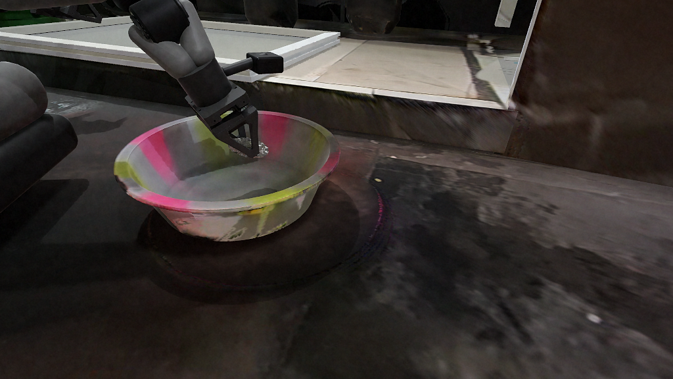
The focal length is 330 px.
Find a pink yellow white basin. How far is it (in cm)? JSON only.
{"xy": [171, 174], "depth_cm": 55.6}
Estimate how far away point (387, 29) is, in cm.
149.0
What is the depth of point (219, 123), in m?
0.44
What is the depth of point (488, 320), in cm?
38.1
